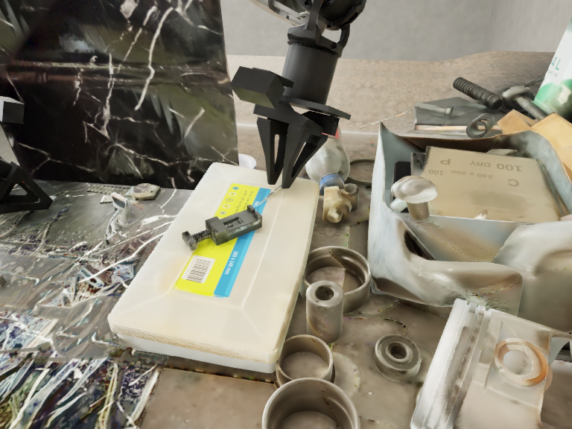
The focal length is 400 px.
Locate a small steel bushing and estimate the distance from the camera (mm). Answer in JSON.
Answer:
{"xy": [327, 297], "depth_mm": 363}

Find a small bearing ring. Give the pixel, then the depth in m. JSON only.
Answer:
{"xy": [389, 343], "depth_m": 0.349}

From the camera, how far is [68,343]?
373 millimetres

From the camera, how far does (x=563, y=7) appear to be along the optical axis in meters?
1.327

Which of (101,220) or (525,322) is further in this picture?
(101,220)

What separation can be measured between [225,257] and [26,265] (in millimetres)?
251

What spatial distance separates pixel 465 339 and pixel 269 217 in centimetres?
24.9

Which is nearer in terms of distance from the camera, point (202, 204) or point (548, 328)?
point (548, 328)

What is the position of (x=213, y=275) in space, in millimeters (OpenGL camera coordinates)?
(-68, -57, -376)

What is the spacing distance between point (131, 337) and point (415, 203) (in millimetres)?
263

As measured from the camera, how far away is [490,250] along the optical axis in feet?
1.177

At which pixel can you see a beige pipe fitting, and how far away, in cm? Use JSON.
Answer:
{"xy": [334, 213], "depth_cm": 49.2}

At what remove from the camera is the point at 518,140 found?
0.496 metres

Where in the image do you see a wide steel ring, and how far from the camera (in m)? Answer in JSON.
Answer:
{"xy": [344, 259], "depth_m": 0.438}

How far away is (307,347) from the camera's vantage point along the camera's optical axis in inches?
13.99

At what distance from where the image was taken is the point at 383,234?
36.5 cm

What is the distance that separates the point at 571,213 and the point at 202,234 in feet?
1.187

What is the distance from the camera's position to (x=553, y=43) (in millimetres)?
1378

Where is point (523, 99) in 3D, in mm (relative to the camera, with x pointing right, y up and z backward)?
(450, 218, -758)

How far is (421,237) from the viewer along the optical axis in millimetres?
359

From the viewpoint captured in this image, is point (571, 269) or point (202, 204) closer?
point (571, 269)
